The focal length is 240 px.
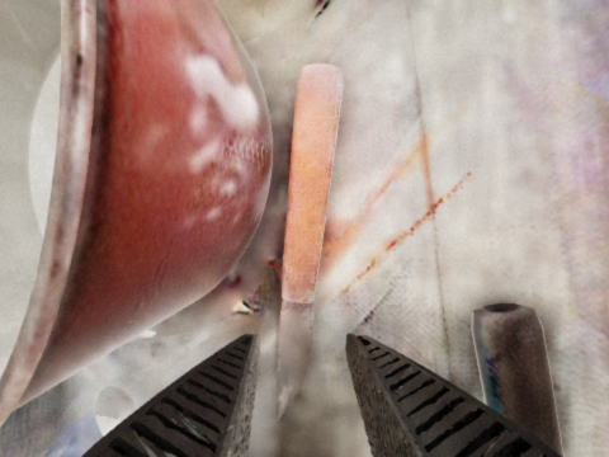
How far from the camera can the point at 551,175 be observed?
97 millimetres

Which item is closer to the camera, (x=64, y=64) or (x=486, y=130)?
(x=64, y=64)

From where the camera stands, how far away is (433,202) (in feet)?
0.359

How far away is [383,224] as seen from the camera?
0.115 m

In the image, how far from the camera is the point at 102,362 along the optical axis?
0.542 ft

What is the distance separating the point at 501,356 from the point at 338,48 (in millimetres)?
143

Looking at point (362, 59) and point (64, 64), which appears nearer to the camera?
point (64, 64)

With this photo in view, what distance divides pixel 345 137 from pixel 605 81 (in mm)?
81

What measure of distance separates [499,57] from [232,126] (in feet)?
0.351

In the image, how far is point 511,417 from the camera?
93 millimetres

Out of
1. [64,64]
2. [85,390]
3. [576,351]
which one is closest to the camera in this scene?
[64,64]

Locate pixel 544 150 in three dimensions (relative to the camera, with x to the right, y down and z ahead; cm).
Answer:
(8.7, -2.9, 9.7)

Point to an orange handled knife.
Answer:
[301, 216]

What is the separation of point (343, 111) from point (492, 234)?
0.082 m

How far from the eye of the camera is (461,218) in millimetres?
107

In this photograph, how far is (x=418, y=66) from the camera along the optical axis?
0.356ft

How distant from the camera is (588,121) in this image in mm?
89

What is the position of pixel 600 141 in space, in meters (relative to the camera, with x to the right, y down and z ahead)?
(0.095, -0.028, 0.087)
